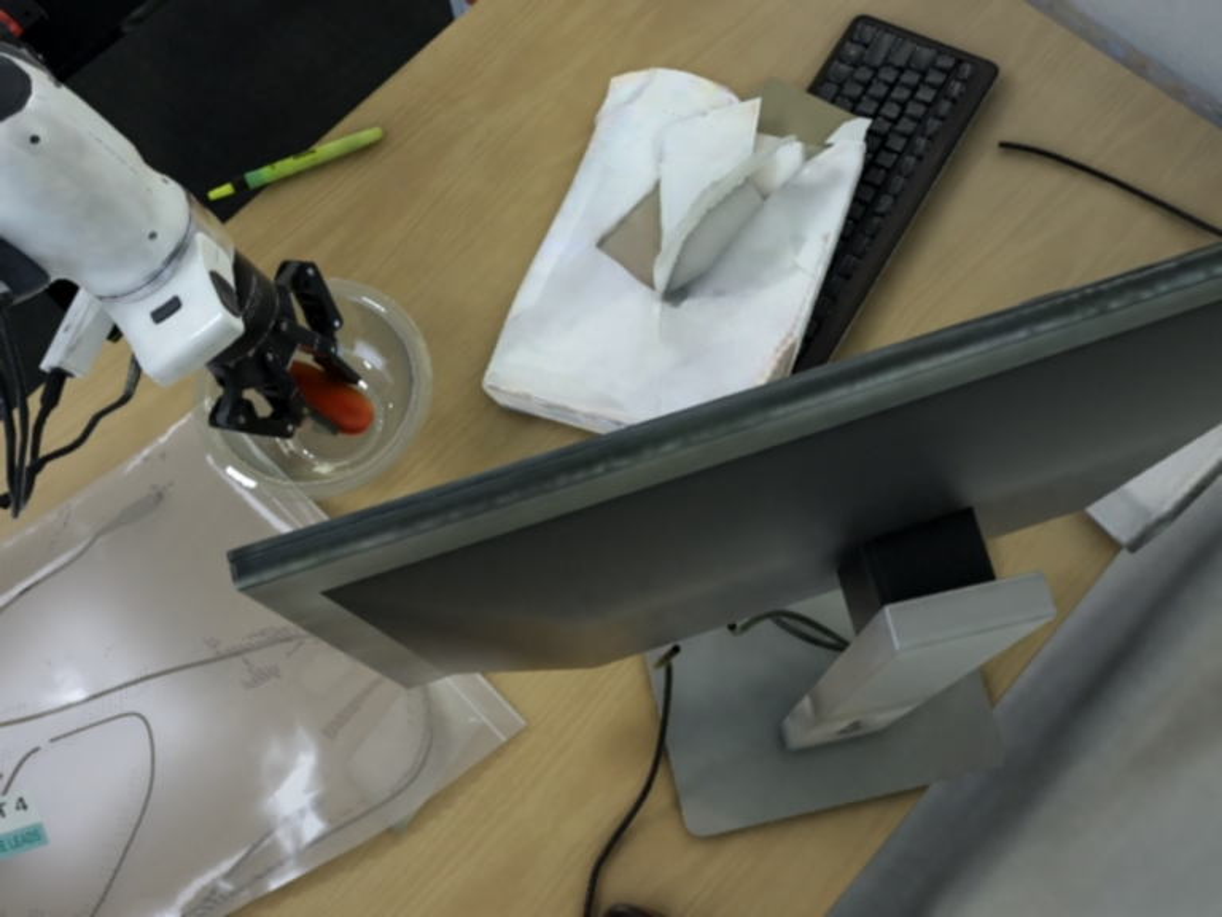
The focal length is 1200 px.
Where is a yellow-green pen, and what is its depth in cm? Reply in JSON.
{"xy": [334, 150], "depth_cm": 104.3}
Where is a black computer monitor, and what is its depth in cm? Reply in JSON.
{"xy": [661, 532], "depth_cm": 47.1}
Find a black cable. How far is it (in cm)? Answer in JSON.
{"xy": [1146, 196], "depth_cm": 101.5}
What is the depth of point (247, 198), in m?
1.866
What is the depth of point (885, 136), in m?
1.019
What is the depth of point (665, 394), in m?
0.910
